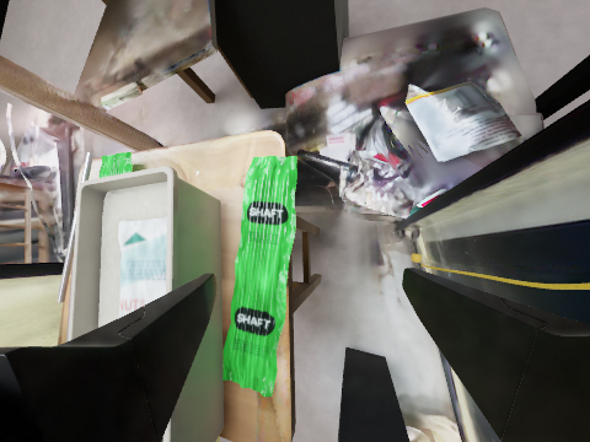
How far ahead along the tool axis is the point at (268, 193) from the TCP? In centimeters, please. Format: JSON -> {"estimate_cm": 15}
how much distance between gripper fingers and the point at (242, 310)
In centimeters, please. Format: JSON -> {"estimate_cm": 16}
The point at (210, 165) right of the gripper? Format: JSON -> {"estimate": false}
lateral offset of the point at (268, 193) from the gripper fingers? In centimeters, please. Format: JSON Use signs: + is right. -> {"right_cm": -3}
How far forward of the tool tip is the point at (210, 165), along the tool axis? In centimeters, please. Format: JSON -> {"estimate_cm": 20}
